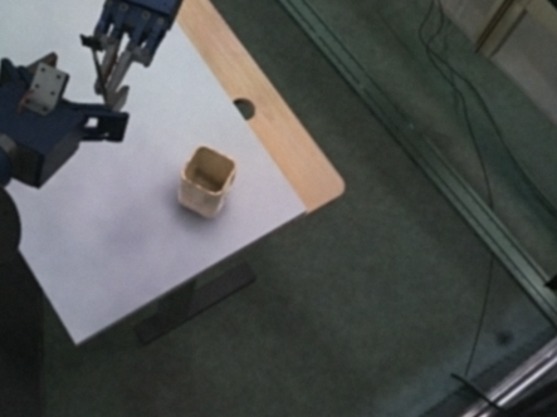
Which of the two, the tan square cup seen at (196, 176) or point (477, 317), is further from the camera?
point (477, 317)
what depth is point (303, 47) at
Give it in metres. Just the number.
2.46
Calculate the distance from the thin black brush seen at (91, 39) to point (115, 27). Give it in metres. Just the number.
0.14
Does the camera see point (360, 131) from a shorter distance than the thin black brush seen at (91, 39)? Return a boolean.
False
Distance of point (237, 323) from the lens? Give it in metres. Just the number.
2.05
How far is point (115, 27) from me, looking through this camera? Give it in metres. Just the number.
0.91
